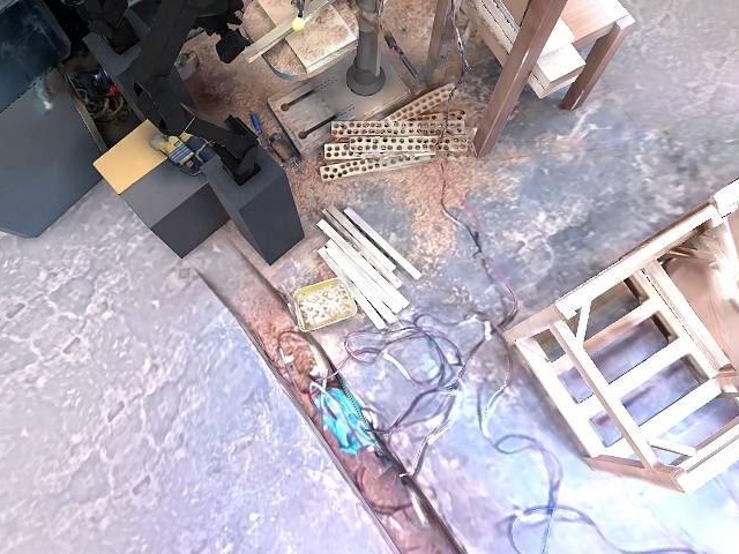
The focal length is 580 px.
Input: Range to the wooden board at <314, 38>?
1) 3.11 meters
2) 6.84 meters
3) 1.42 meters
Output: 3) 1.42 meters
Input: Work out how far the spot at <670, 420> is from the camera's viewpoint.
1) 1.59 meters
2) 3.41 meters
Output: 1) 1.59 meters
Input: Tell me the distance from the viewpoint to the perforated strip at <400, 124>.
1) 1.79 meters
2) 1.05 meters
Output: 1) 1.79 meters
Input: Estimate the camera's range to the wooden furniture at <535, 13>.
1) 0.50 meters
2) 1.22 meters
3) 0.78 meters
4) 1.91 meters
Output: 2) 1.22 meters
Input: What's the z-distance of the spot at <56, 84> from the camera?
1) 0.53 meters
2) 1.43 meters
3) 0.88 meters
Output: 2) 1.43 meters
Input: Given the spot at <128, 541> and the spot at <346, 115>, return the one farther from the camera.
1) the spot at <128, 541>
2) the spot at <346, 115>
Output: 2) the spot at <346, 115>
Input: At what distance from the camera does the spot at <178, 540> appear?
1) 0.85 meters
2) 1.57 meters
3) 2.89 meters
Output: 2) 1.57 meters
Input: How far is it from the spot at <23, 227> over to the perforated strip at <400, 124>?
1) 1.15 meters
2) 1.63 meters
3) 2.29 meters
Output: 1) 1.15 meters
